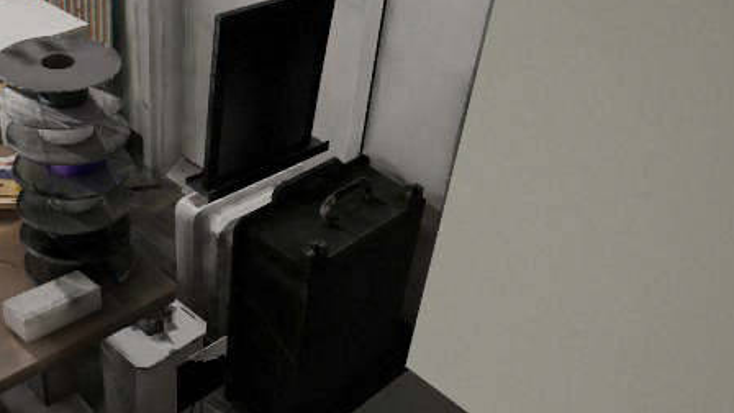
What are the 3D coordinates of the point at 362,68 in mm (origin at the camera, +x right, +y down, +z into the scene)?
(-12, -360, 2138)

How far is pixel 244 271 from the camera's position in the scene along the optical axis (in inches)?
77.85

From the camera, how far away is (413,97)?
207.7 centimetres

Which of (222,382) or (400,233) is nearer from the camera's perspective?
(222,382)

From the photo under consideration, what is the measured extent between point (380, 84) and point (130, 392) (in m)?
0.99

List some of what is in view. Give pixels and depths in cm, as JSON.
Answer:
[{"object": "hard case", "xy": [305, 312], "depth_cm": 189.7}, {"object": "white block", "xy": [41, 307], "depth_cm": 133.1}, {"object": "filament spool", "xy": [74, 84], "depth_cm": 123.9}]

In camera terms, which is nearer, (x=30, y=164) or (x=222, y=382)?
(x=30, y=164)

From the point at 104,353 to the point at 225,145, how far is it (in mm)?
749

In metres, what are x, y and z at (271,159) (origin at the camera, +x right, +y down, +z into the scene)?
(-0.182, -0.089, 1.544)

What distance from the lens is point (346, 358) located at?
2.21 meters

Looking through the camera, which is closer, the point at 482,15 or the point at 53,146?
the point at 53,146

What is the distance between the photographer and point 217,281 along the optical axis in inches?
87.72

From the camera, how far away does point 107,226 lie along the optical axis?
1.41 metres

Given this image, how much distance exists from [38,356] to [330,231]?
79.8 centimetres

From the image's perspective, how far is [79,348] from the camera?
1.37m

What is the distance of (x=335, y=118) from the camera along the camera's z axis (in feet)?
8.14

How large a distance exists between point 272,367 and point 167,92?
1.27 meters

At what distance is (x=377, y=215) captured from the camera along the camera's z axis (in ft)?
6.63
